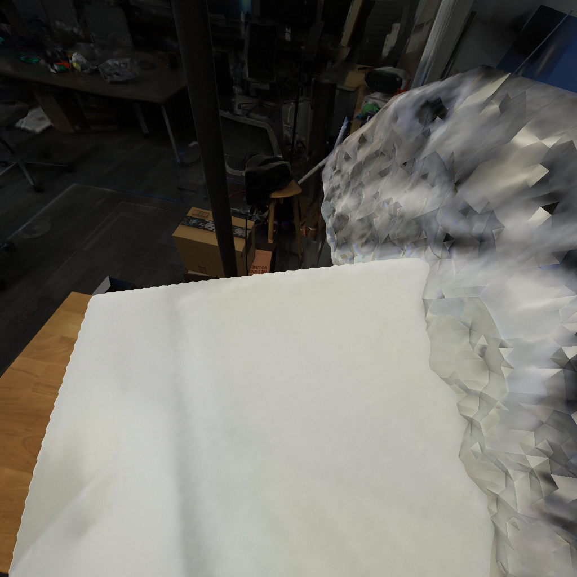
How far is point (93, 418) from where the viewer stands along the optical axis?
8.7 centimetres

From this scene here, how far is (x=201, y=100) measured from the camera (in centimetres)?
24.5

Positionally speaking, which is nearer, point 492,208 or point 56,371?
point 492,208

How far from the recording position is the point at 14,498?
511 millimetres

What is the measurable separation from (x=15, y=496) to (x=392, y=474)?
856 mm

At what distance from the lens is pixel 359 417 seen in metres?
0.073

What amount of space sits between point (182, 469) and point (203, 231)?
1148 mm

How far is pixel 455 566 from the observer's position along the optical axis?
0.062 metres

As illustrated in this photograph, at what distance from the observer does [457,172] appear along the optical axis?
0.069 meters

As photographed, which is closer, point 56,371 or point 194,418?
point 194,418

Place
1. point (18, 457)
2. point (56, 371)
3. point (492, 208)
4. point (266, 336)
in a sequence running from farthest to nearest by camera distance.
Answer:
1. point (56, 371)
2. point (18, 457)
3. point (266, 336)
4. point (492, 208)

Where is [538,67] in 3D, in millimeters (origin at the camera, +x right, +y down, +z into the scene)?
(1107, -978, 1057)

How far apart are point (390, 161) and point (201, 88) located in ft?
0.791

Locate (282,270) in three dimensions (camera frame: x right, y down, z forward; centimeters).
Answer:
(-5.6, -15.8, 206.7)

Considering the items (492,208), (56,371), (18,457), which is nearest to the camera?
(492,208)

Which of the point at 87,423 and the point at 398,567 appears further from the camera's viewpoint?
the point at 87,423

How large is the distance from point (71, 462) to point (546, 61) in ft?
6.001

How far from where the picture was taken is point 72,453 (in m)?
0.084

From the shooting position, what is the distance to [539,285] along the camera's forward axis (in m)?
0.054

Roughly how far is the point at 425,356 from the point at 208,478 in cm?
7.7

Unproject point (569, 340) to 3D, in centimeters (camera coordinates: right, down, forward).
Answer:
(6.0, 1.1, 5.1)

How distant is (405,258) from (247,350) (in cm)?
6.3

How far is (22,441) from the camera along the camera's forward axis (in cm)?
56.6
